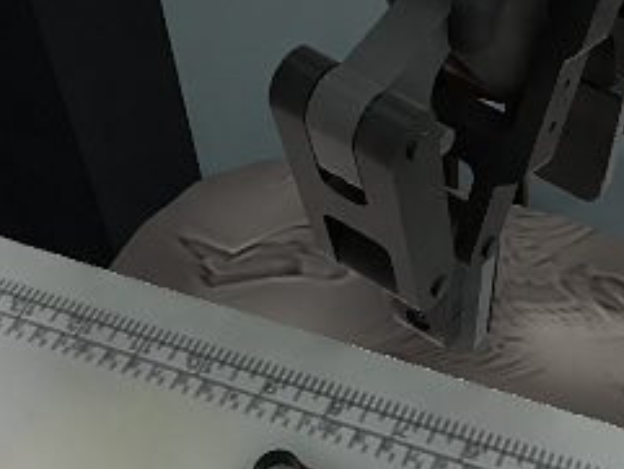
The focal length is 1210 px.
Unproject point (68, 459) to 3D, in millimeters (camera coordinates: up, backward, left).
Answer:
(-77, -426, 83)

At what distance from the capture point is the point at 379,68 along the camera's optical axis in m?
0.189

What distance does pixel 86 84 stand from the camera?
94.6 centimetres

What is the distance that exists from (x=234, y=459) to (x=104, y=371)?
0.063 meters

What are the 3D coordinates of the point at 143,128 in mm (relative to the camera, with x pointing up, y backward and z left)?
(89, -1041, 140)

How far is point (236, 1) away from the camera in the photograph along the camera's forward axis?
72.81 inches

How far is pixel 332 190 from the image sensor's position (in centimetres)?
20.6

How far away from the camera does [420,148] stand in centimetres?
18.5

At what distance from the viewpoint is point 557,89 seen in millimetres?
214

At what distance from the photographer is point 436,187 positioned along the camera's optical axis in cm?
20.3

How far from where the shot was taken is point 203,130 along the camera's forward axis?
1664mm

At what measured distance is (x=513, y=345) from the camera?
57.1 cm

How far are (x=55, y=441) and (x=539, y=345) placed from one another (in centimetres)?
24.4

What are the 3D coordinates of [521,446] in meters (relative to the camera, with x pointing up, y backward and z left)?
(-0.073, -0.410, -0.072)
